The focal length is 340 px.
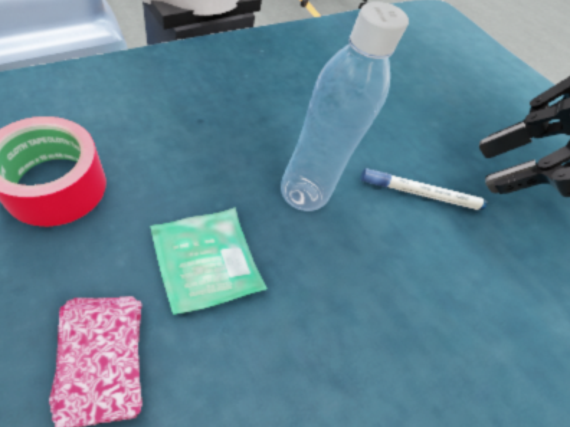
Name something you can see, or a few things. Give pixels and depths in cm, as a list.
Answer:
- white marker pen (474, 203): 43.6 cm
- green packet (202, 243): 32.0 cm
- red tape roll (62, 137): 32.1 cm
- clear bottle (340, 112): 28.1 cm

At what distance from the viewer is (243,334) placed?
0.944 feet

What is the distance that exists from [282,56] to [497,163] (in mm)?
323

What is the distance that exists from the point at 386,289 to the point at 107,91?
1.320 feet

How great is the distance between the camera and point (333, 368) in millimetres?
292

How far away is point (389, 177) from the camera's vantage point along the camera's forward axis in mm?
423

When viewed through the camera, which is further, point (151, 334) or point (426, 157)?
point (426, 157)

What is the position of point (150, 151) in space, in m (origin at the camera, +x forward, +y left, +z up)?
(0.381, 0.161, 0.067)

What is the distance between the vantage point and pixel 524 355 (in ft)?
1.14

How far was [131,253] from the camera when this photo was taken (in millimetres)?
303

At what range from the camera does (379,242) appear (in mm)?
385

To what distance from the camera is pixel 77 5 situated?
1.744 ft

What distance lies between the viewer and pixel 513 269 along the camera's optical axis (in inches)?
16.01

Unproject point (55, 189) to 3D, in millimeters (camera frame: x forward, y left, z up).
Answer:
(272, 204, 19)

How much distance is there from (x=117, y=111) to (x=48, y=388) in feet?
1.04

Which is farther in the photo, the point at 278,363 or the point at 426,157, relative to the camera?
the point at 426,157

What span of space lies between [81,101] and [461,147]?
48.6cm
